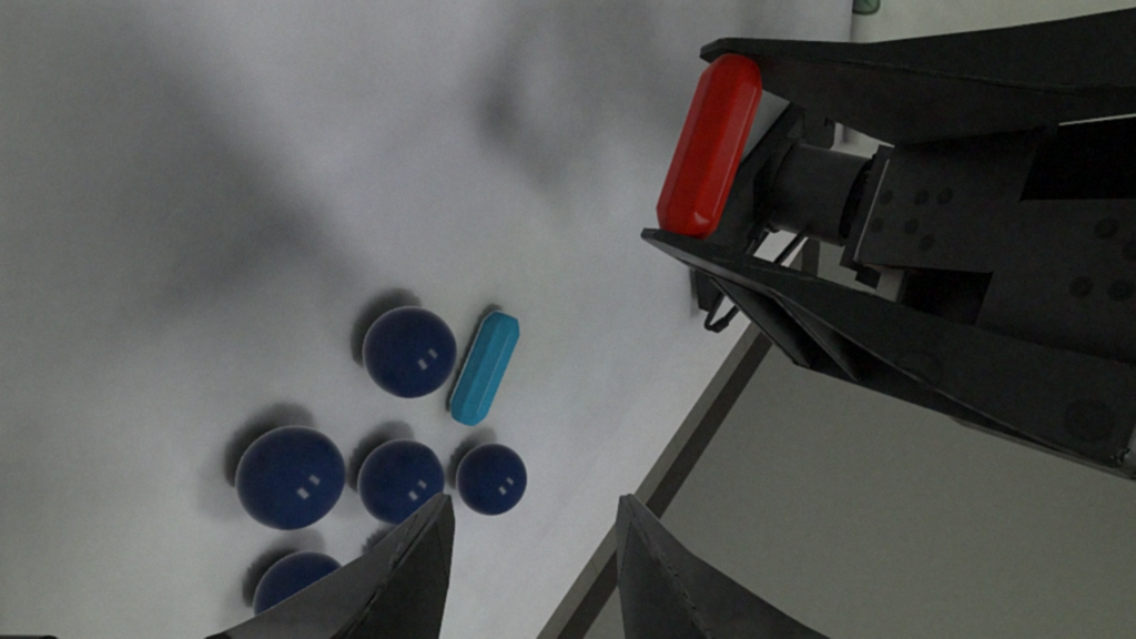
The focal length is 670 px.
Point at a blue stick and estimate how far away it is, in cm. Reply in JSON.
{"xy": [496, 358], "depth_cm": 29.4}
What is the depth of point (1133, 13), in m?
0.15
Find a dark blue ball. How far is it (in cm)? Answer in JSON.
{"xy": [421, 341], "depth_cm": 23.4}
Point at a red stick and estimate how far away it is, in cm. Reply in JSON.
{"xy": [728, 123], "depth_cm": 18.1}
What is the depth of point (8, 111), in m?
0.15
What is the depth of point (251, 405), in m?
0.22
